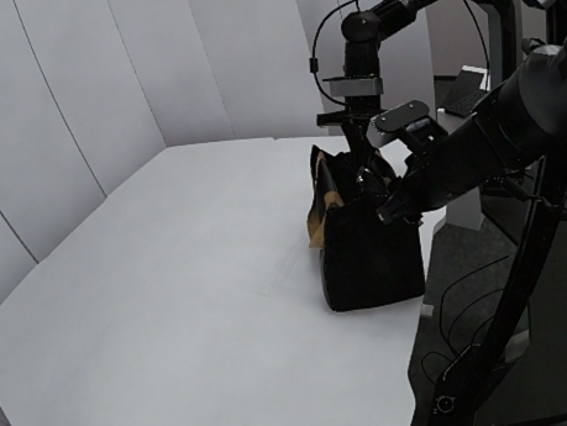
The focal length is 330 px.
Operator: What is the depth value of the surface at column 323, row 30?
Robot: 1.051 meters
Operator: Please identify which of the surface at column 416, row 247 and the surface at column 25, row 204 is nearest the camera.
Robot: The surface at column 416, row 247
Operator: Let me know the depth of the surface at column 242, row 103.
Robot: 1.185 meters
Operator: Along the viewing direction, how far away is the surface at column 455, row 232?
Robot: 1.574 meters
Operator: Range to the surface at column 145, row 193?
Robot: 1.096 meters
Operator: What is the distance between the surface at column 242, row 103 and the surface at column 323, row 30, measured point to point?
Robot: 0.408 meters
